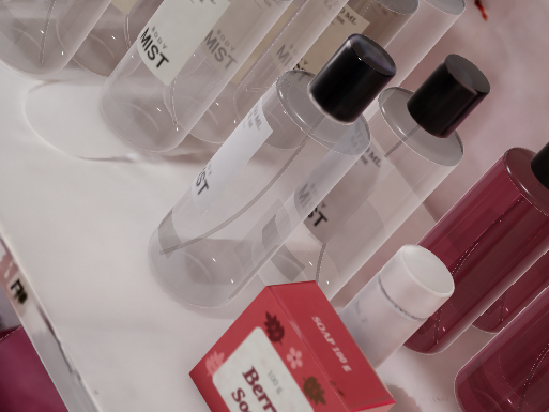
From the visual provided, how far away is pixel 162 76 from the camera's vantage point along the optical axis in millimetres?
754

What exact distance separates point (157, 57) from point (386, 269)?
0.587 feet

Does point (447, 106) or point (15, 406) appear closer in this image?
point (447, 106)

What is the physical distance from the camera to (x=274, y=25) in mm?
778

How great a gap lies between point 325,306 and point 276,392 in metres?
0.05

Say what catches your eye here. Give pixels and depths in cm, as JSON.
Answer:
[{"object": "dark pink bottle", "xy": [507, 368], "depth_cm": 77.1}, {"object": "clear bottle", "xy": [27, 24], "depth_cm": 74.8}, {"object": "red carton", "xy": [281, 334], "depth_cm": 64.2}]

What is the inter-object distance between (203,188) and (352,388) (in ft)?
0.42

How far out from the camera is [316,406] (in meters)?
0.63

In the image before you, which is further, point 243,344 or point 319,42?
point 319,42

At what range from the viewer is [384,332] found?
0.67 meters

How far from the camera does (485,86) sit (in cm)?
70.6

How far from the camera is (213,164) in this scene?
68.9 cm

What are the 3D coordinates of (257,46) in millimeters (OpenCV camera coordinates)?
(-9, -88, 786)

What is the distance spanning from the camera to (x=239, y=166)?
672 mm

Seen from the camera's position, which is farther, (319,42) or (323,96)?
(319,42)

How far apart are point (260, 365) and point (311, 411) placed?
1.38 inches

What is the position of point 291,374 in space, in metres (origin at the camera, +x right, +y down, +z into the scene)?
(0.008, 0.075, 0.639)

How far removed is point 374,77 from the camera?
64.4 centimetres
